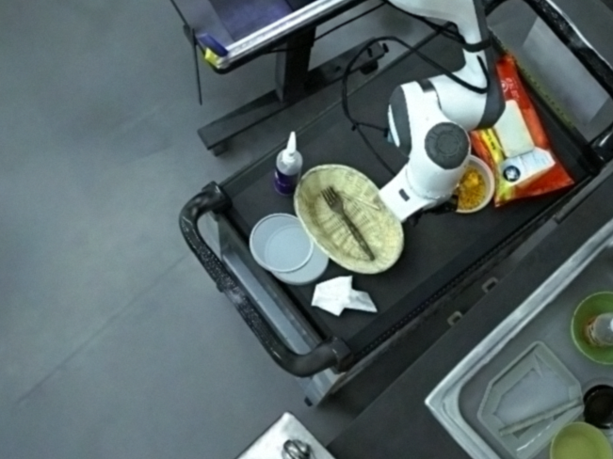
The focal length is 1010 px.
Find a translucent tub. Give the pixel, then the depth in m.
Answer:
(524, 449), 1.935 m

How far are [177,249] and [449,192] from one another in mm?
1274

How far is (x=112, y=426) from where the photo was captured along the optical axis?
103.15 inches

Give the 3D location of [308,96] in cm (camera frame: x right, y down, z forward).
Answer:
(0.5, -36.8, 280.1)

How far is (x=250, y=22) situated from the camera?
205.3 cm

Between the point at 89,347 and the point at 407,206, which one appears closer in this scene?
the point at 407,206

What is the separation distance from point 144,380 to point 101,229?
429 mm

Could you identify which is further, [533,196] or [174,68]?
[174,68]

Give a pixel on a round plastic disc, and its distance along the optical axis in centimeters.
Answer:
(295, 250), 190.4 centimeters

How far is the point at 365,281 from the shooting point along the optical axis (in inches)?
75.56

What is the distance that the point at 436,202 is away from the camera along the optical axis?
5.387ft

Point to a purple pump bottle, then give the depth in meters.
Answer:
(287, 173), 1.818 meters

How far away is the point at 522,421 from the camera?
193.6cm

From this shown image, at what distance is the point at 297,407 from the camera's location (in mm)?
2661

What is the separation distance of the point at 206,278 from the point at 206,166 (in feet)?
1.053

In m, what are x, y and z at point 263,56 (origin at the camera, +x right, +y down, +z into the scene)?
(-0.124, -0.495, 2.909)

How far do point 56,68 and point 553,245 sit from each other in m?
1.581

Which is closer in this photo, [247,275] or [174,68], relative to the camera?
[247,275]

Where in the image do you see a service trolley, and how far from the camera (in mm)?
(308, 342), 2220 mm

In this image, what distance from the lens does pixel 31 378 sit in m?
2.639

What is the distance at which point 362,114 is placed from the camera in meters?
2.007
